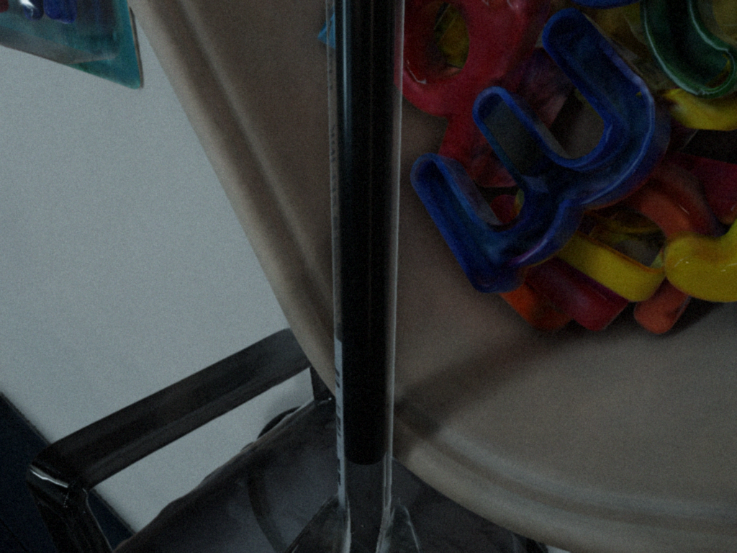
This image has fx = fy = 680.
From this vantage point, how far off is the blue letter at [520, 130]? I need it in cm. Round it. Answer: 9cm
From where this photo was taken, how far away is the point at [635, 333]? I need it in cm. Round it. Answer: 11cm
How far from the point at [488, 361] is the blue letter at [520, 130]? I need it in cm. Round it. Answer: 4cm
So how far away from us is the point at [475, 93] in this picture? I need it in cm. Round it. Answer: 10cm
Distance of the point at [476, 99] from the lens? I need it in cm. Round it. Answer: 10cm
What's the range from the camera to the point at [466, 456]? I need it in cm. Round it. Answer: 10cm
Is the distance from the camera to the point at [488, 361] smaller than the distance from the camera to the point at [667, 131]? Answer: No
